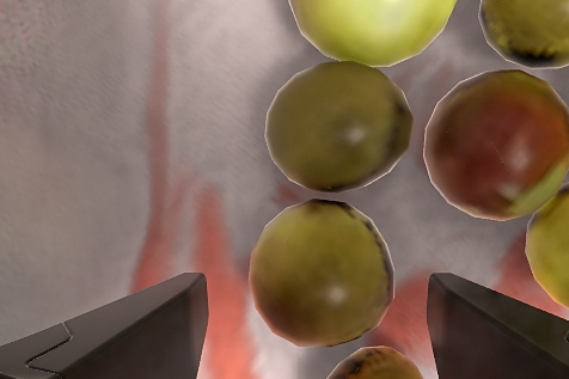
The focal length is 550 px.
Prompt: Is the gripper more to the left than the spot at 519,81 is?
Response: yes

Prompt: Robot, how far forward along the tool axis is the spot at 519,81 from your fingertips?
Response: 1.5 centimeters

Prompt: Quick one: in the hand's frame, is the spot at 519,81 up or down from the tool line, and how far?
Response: up by 4.1 centimeters

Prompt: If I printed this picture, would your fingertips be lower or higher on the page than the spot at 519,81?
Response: lower

